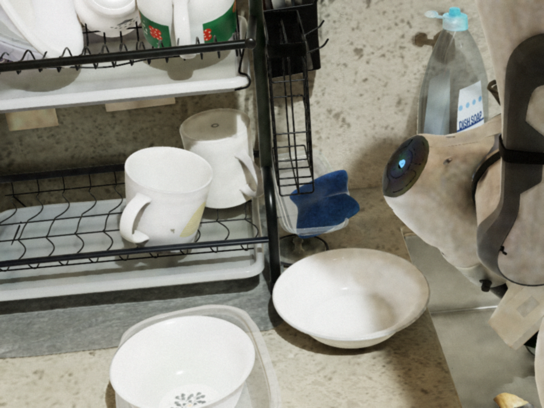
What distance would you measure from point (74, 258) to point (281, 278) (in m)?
0.251

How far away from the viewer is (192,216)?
3.490 feet

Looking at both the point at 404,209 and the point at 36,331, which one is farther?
the point at 36,331

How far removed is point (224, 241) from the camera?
1.058 metres

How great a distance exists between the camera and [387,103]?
125.7 cm

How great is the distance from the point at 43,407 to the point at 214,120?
0.432 m

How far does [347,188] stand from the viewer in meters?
1.156

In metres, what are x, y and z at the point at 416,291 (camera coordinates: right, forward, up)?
(0.168, 1.019, -0.102)

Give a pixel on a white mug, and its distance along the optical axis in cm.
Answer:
(168, 190), 113.7 cm

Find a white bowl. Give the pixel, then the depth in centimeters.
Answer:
[153, 356], 94.6 centimeters

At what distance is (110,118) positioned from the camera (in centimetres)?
124.9

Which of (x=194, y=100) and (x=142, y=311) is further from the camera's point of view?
(x=194, y=100)

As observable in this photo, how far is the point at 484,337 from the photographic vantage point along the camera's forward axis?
123.6cm

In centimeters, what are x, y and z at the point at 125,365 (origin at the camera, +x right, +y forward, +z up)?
(-15.2, 91.2, -16.8)

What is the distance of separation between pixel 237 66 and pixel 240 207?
0.251m

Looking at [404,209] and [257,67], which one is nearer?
[404,209]

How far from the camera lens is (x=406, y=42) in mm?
1214

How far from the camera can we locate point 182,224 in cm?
106.3

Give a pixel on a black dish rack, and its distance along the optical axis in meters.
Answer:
(290,32), 1.123 meters

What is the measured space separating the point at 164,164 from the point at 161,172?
0.012 meters
